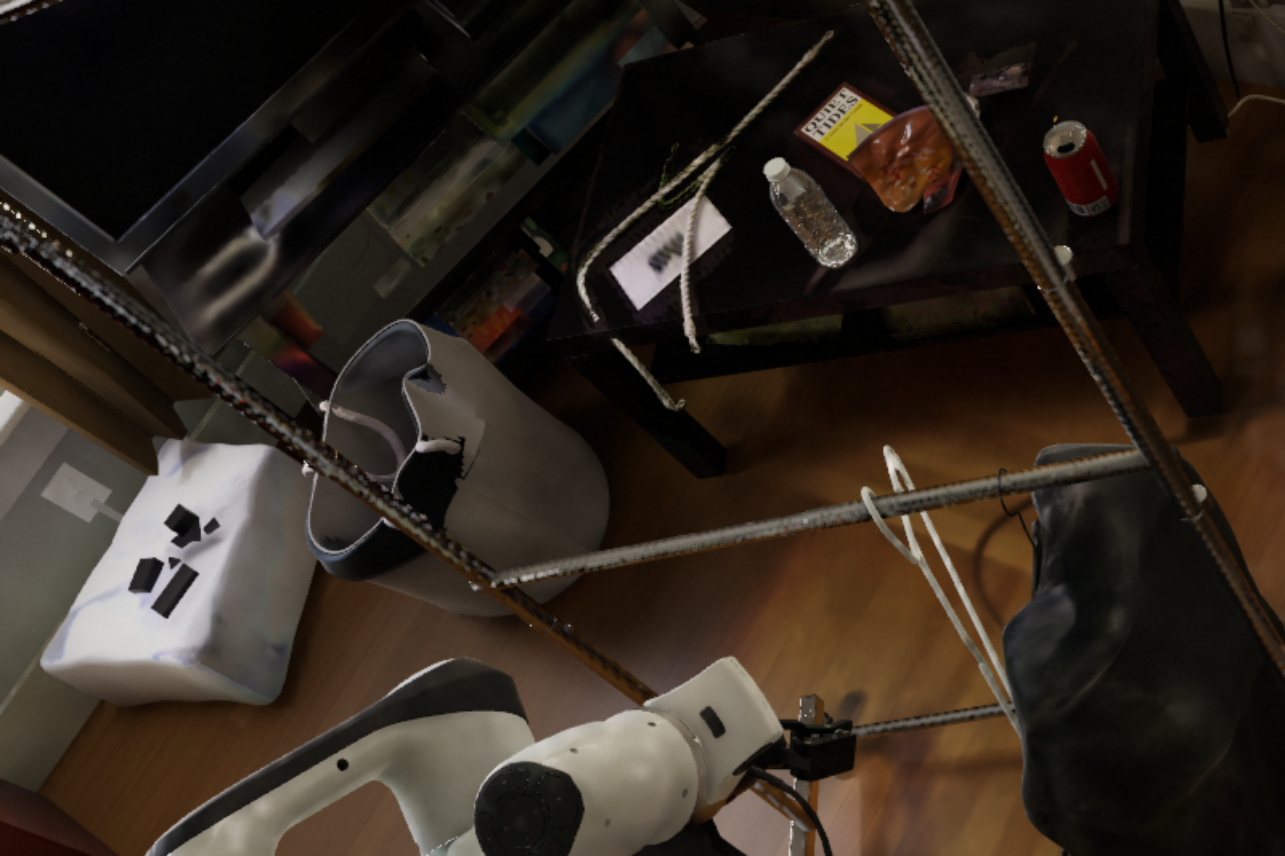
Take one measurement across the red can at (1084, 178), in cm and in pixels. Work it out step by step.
True span ~ 13.0 cm
Edges: (1057, 123), (1102, 213)
Apparent span = sqrt((1102 - 1057)**2 + (213 - 123)**2) = 101 px
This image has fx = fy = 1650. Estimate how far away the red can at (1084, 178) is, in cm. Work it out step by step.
Depth = focal length * true span / apparent span = 1650 * 13.0 / 101 = 212.4 cm
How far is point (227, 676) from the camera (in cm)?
288.5
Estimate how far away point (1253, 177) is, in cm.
257.1
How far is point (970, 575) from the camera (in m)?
2.434
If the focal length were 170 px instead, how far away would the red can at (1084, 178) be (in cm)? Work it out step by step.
Depth = focal length * true span / apparent span = 170 * 13.0 / 101 = 21.9 cm
